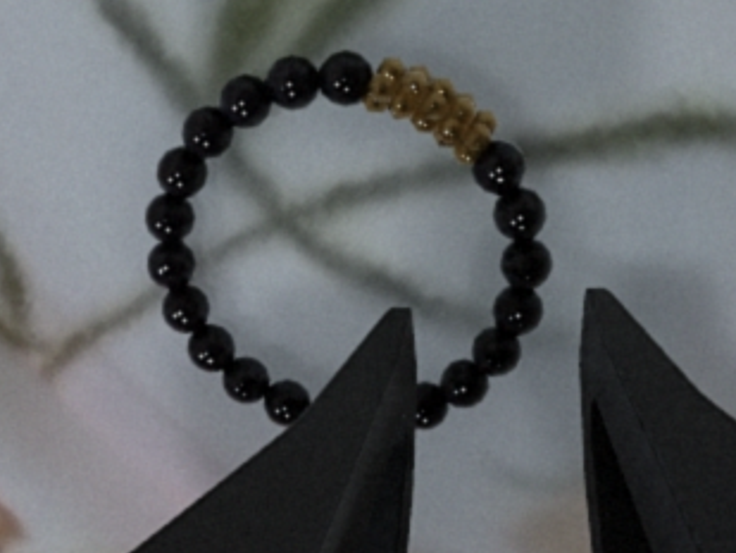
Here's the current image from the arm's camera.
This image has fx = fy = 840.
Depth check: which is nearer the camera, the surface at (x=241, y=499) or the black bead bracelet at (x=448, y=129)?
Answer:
Going with the surface at (x=241, y=499).
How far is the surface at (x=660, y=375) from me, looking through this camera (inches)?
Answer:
The depth is 3.1 inches.
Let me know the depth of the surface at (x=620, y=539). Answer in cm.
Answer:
Maybe 9.3 centimetres.
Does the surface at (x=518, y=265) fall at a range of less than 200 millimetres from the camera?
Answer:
Yes.
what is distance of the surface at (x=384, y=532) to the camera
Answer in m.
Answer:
0.100 metres.
